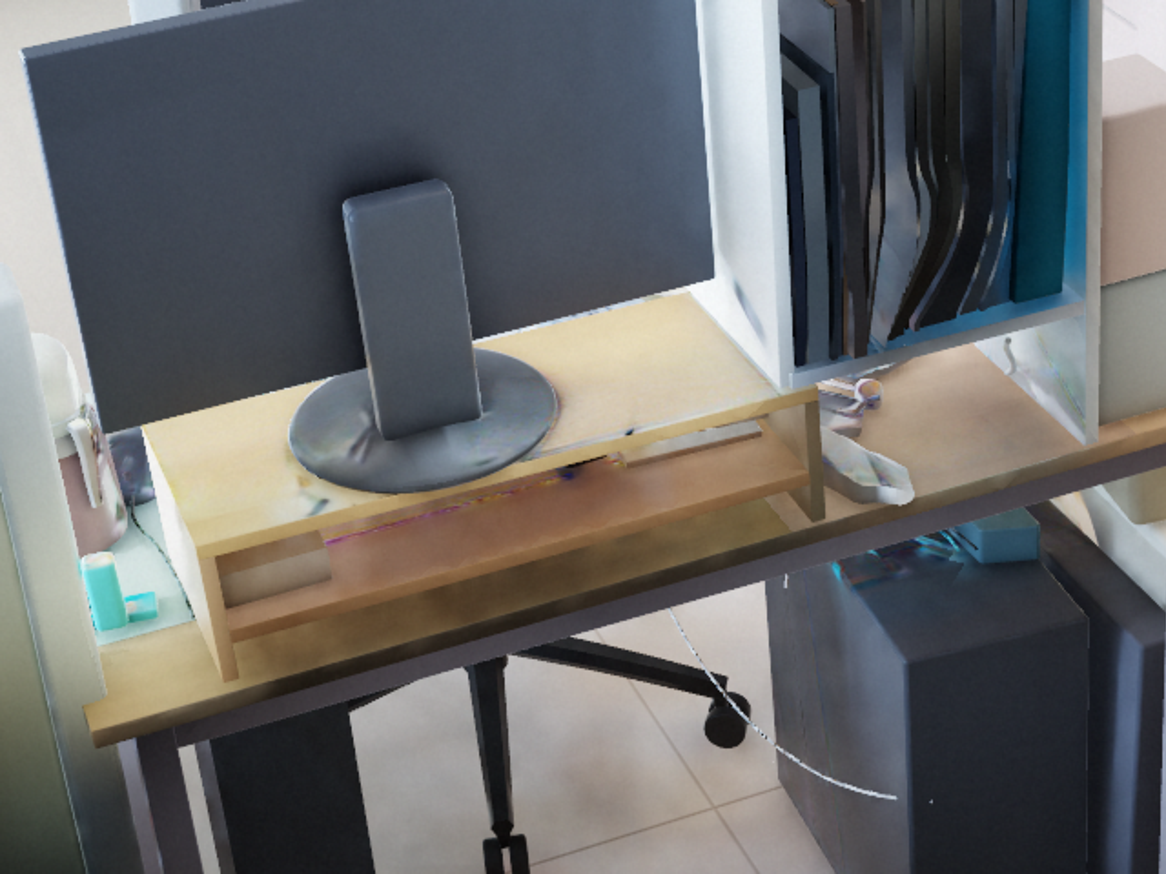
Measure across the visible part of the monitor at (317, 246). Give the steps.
Physical span ≈ 49.8 cm
Edge pixels: (63, 265), (712, 219)
Span in the image = √((712 - 63)² + (265 - 219)²) = 651 px
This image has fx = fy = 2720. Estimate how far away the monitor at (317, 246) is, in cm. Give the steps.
Depth = focal length × physical span / span in the image = 2720 × 49.8 / 651 = 208.1 cm
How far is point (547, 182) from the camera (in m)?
2.051
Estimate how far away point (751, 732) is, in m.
3.144
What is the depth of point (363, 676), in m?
2.103
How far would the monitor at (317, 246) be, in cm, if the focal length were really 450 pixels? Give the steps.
Depth = focal length × physical span / span in the image = 450 × 49.8 / 651 = 34.4 cm
